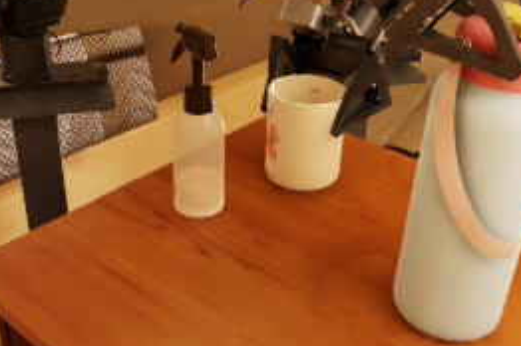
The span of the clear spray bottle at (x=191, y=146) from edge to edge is 4.8 centimetres.
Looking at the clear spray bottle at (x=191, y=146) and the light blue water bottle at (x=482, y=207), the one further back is the clear spray bottle.
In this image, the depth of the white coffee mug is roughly 64.1 centimetres.
